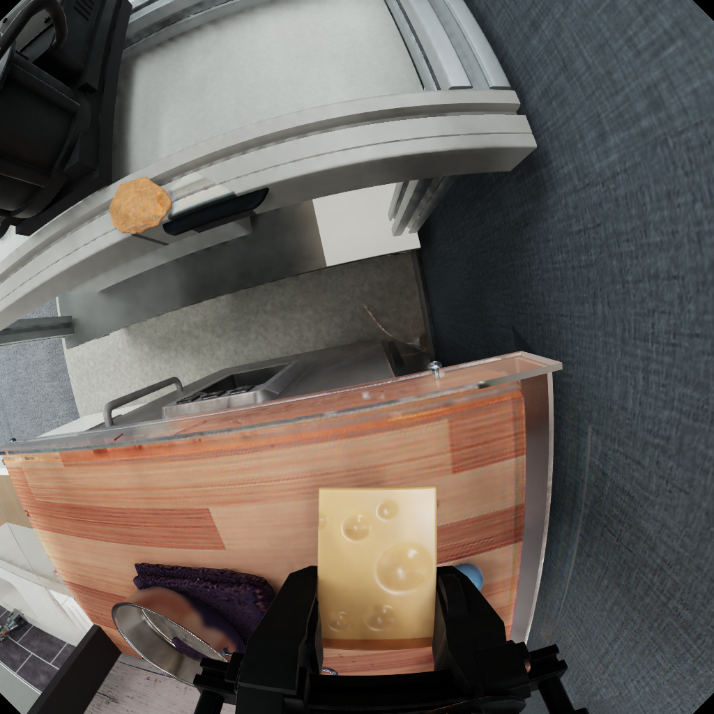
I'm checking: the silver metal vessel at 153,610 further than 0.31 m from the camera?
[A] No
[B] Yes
[A] No
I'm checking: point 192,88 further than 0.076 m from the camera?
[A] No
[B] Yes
[B] Yes
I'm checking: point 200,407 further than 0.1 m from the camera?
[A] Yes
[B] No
[A] Yes
